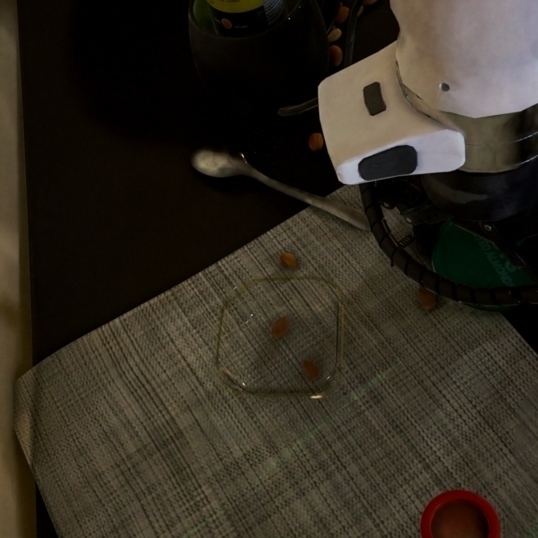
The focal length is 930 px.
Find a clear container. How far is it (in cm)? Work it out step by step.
Pixel: (267, 373)
Endpoints: (216, 336), (347, 336)
Size in the image = 347 - 216 = 131 px
True size ≈ 8.8 cm
Depth = focal length × true size / size in the image = 930 × 8.8 / 131 = 62.5 cm
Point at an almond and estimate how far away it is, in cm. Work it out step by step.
Pixel: (281, 323)
Endpoints: (271, 335), (289, 317)
Size in the image = √((289 - 271)² + (335 - 317)²) = 25 px
True size ≈ 1.7 cm
Depth = focal length × true size / size in the image = 930 × 1.7 / 25 = 63.2 cm
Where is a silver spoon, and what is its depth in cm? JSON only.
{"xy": [204, 161], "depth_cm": 74.0}
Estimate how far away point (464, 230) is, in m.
0.666
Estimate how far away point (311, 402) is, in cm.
62.7
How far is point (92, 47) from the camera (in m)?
0.857
